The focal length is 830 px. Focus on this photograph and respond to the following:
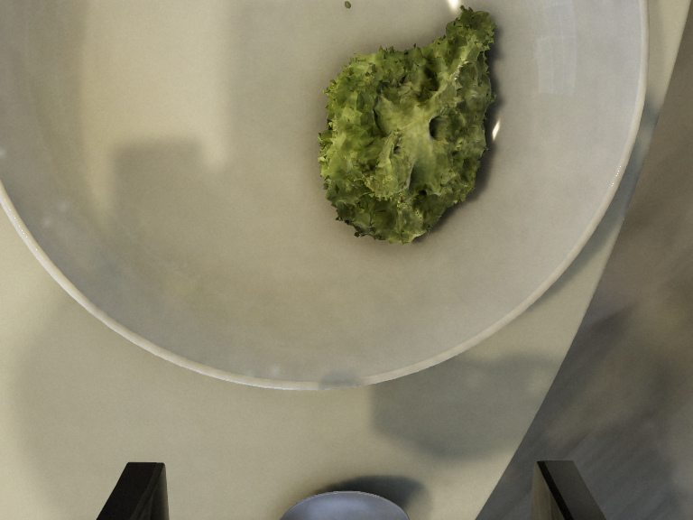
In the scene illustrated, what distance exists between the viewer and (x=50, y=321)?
0.915 feet

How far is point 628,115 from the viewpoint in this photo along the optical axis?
0.233 m

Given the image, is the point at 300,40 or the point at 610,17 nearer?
the point at 610,17

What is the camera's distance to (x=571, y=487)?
5.73 inches

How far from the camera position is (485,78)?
25.1cm

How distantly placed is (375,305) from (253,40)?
0.299ft

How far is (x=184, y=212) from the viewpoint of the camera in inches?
10.22

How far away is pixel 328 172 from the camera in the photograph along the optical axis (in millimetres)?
243

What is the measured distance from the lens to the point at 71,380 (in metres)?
0.286

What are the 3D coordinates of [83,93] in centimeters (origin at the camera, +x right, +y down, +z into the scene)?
(-7.6, -4.8, 24.1)

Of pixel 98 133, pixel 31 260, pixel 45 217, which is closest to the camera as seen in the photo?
pixel 45 217

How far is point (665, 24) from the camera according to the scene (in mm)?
283

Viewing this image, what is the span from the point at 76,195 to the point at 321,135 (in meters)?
0.074

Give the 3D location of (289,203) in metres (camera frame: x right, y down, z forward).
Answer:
(-0.019, -0.018, 0.269)

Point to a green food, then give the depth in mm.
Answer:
(407, 157), 236 mm

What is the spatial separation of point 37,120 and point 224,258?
6.9 centimetres

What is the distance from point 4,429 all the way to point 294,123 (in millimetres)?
146

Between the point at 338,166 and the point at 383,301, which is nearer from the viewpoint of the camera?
the point at 338,166
